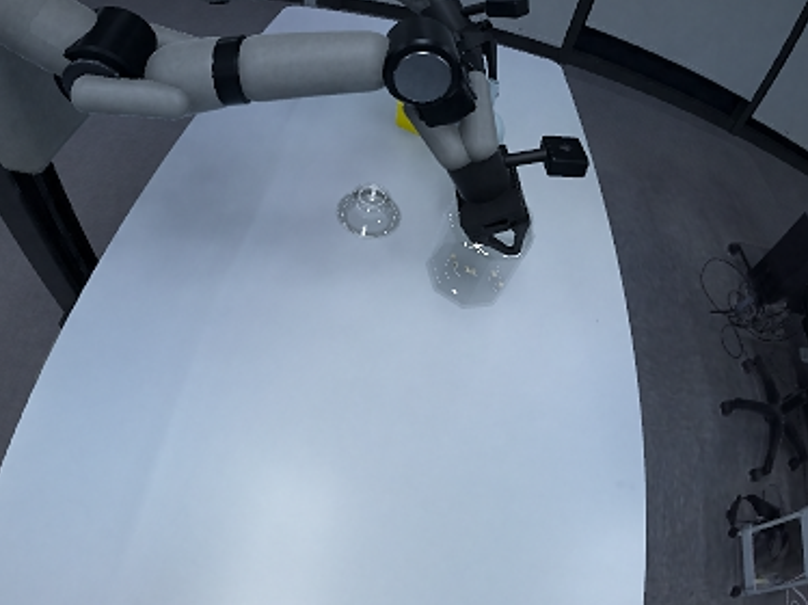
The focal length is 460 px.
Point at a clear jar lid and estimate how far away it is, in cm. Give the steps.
Position in the image: (357, 214)
Edge pixels: (345, 230), (392, 196)
Size in the image = sqrt((392 - 345)**2 + (230 - 196)**2) = 58 px
Physical size ~ 8.2 cm
Depth = focal length * physical size / size in the image = 460 * 8.2 / 58 = 65.0 cm
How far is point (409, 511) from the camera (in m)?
0.457
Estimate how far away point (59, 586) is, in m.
0.348
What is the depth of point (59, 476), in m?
0.423
